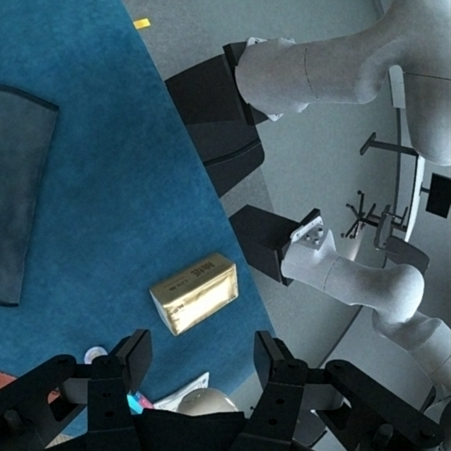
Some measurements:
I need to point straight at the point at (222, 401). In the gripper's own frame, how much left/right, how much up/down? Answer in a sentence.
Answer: To center the point at (222, 401) on the tool axis, the gripper moves 23 mm to the right and 239 mm down.
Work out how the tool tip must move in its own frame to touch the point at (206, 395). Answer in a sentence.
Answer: The fingertips will meet the point at (206, 395) after a gripper-frame move of 7 mm to the left, 229 mm down and 237 mm forward.
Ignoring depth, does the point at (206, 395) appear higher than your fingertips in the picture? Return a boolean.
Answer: False.
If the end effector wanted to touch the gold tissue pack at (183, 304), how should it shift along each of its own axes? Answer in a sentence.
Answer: Using the gripper's own axes, the move from the fingertips to the gold tissue pack at (183, 304) is 45 mm to the left, 56 mm down and 272 mm forward.
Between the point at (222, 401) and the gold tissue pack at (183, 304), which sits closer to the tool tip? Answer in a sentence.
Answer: Given the point at (222, 401) and the gold tissue pack, the closer one to the gripper is the gold tissue pack.
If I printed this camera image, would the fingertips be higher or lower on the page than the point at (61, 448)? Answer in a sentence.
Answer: The fingertips are higher in the camera image.
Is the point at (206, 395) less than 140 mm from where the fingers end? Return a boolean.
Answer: false
